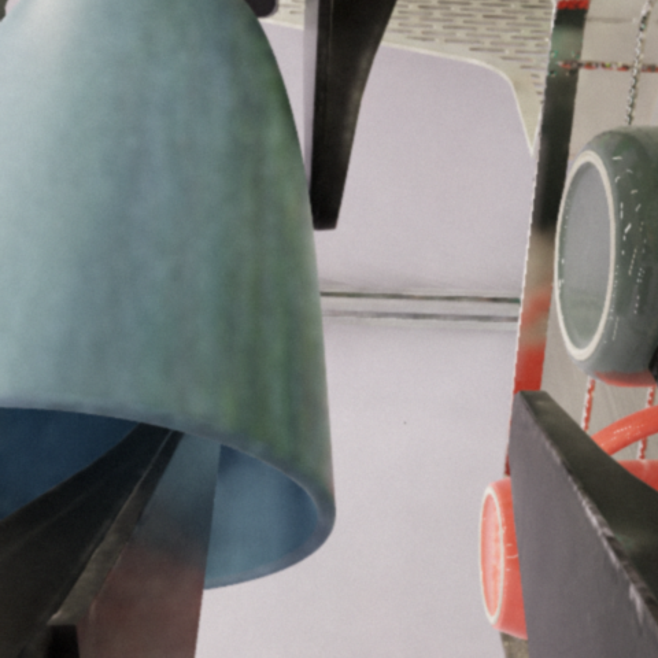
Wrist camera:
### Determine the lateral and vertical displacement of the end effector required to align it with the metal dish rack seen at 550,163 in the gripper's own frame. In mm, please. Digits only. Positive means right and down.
[83, -30]

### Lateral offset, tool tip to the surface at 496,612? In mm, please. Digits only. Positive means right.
56

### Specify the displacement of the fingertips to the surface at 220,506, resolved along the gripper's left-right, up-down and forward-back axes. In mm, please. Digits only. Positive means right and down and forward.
[-27, 13, 12]

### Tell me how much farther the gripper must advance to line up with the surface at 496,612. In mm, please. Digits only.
160

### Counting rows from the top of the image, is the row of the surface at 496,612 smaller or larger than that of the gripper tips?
larger

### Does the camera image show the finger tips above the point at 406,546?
yes

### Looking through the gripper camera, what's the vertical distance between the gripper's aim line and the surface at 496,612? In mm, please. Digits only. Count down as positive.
140

